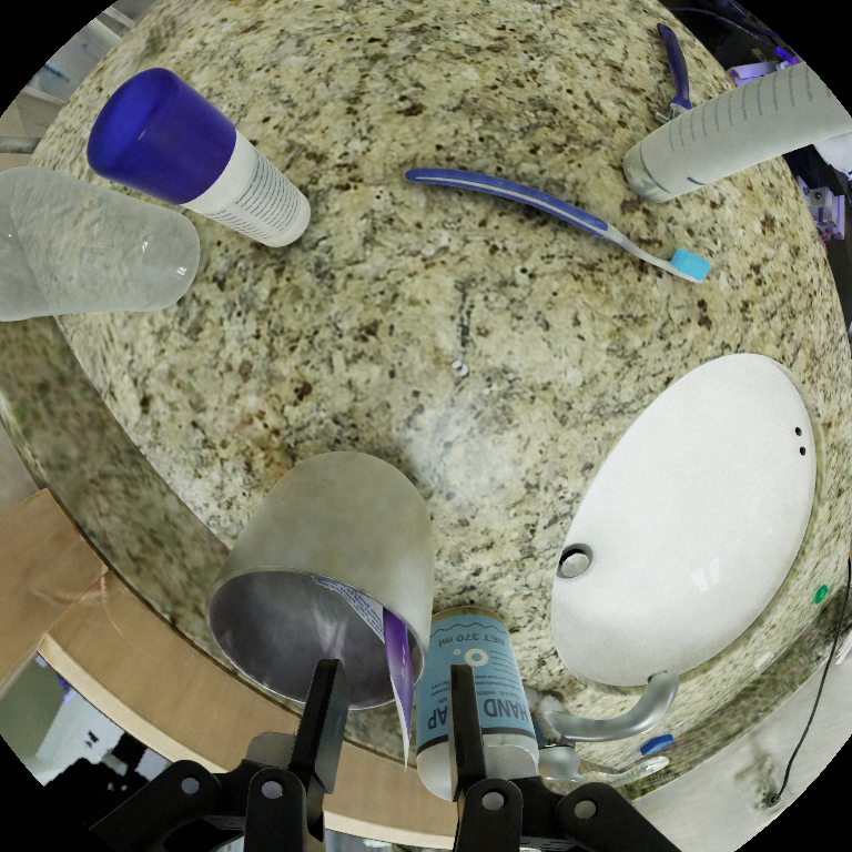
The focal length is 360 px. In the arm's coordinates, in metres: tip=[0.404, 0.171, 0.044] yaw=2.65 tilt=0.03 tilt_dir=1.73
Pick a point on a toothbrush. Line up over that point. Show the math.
Toothbrush: at (699, 270)
Spot straight below the gripper: (396, 668)
Gap right in the picture ≈ 0.170 m
Gap up in the picture ≈ 0.142 m
Picture right, in the arm's axes = (cos(yaw), sin(yaw)) = (cos(2.65), sin(2.65)) = (-0.882, 0.472)
Picture up, in the arm's axes = (-sin(yaw), cos(yaw)) = (-0.472, -0.882)
Move = gap right × picture right + gap up × picture up = 0.170 × (-0.882, 0.472) + 0.142 × (-0.472, -0.882) = (-0.217, -0.045) m
New position = tip + move = (0.404, 0.171) + (-0.217, -0.045) = (0.187, 0.126) m
Distance to move = √((-0.217)² + (-0.045)²) = 0.222 m
Lined up before moving (within 0.02 m)? 0.222 ≥ 0.02, so no
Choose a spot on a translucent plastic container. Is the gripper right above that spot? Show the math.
Translucent plastic container: at (66, 269)
Spot straight below the gripper: (396, 668)
Gap right in the picture ≈ -0.118 m
Gap up in the picture ≈ 0.132 m
Picture right, in the arm's axes = (cos(yaw), sin(yaw)) = (cos(2.65), sin(2.65)) = (-0.882, 0.472)
Picture up, in the arm's axes = (-sin(yaw), cos(yaw)) = (-0.472, -0.882)
Move = gap right × picture right + gap up × picture up = -0.118 × (-0.882, 0.472) + 0.132 × (-0.472, -0.882) = (0.042, -0.172) m
New position = tip + move = (0.404, 0.171) + (0.042, -0.172) = (0.446, -0.001) m
Distance to move = √(0.042² + (-0.172)²) = 0.177 m
Lined up (within 0.02 m)? 0.177 ≥ 0.02, so no
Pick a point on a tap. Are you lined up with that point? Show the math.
Tap: at (575, 728)
Spot straight below the gripper: (396, 668)
Gap right in the picture ≈ 0.137 m
Gap up in the picture ≈ -0.212 m
Picture right, in the arm's axes = (cos(yaw), sin(yaw)) = (cos(2.65), sin(2.65)) = (-0.882, 0.472)
Picture up, in the arm's axes = (-sin(yaw), cos(yaw)) = (-0.472, -0.882)
Move = gap right × picture right + gap up × picture up = 0.137 × (-0.882, 0.472) + (-0.212) × (-0.472, -0.882) = (-0.021, 0.252) m
New position = tip + move = (0.404, 0.171) + (-0.021, 0.252) = (0.383, 0.423) m
Distance to move = √((-0.021)² + 0.252²) = 0.253 m
Lined up (within 0.02 m)? 0.253 ≥ 0.02, so no
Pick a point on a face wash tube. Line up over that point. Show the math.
Face wash tube: at (696, 148)
Spot straight below the gripper: (396, 668)
Gap right in the picture ≈ 0.128 m
Gap up in the picture ≈ 0.189 m
Picture right, in the arm's axes = (cos(yaw), sin(yaw)) = (cos(2.65), sin(2.65)) = (-0.882, 0.472)
Picture up, in the arm's axes = (-sin(yaw), cos(yaw)) = (-0.472, -0.882)
Move = gap right × picture right + gap up × picture up = 0.128 × (-0.882, 0.472) + 0.189 × (-0.472, -0.882) = (-0.202, -0.106) m
New position = tip + move = (0.404, 0.171) + (-0.202, -0.106) = (0.202, 0.065) m
Distance to move = √((-0.202)² + (-0.106)²) = 0.228 m
Lined up before moving (within 0.02 m)? 0.228 ≥ 0.02, so no
